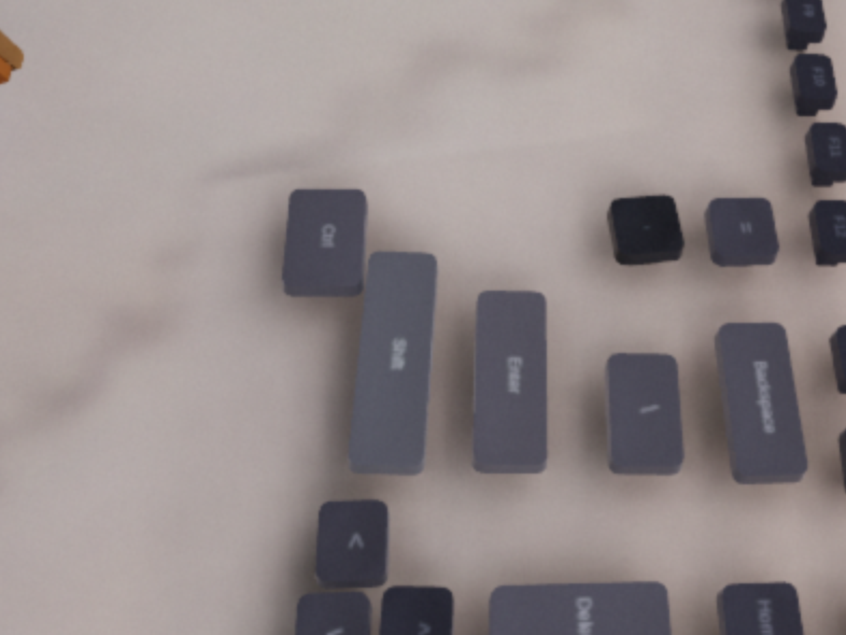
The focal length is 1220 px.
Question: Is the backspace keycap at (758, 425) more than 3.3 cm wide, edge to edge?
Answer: no

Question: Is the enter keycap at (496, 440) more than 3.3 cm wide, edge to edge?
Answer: no

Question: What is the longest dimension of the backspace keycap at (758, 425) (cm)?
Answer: I'd put the backspace keycap at (758, 425) at 3.5 cm.

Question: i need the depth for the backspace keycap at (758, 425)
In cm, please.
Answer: 25.7 cm.

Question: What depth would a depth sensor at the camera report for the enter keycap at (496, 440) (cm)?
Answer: Around 25.0 cm.

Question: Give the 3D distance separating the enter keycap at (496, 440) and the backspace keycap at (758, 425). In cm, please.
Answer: About 5.5 cm, straight-line.

